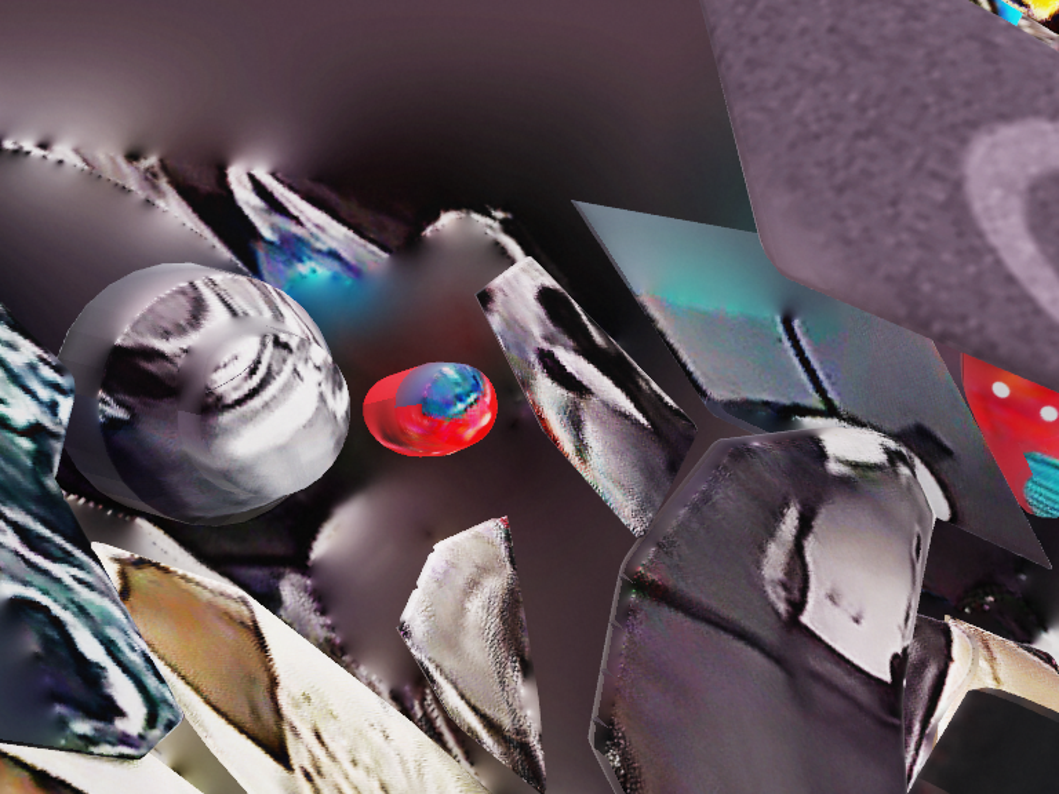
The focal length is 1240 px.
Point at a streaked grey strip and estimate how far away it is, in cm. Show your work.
Pixel: (557, 361)
Edges: (542, 429), (627, 355)
Apparent size = sqrt((627 - 542)**2 + (429 - 355)**2) = 113 px
True size ~ 6.2 cm
Depth = focal length * true size / apparent size = 1240 * 6.2 / 113 = 68.0 cm
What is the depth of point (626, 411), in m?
0.642
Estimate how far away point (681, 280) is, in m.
0.661
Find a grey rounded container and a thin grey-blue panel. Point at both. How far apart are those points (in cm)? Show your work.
Grey rounded container: pixel (149, 439), depth ~ 63.2 cm
Thin grey-blue panel: pixel (879, 375), depth ~ 62.5 cm
Difference in the image plane ~ 37.1 cm
Depth difference = 63.2 - 62.5 = 0.7 cm
Distance = sqrt(difference in the image plane**2 + depth difference**2) = sqrt(37.1**2 + 0.7**2) = 37.1 cm
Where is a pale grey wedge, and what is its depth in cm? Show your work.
Pixel: (458, 630)
Edges: (423, 672), (530, 653)
Apparent size = sqrt((530 - 423)**2 + (672 - 653)**2) = 109 px
True size ~ 5.3 cm
Depth = focal length * true size / apparent size = 1240 * 5.3 / 109 = 60.3 cm
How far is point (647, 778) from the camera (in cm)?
53.8
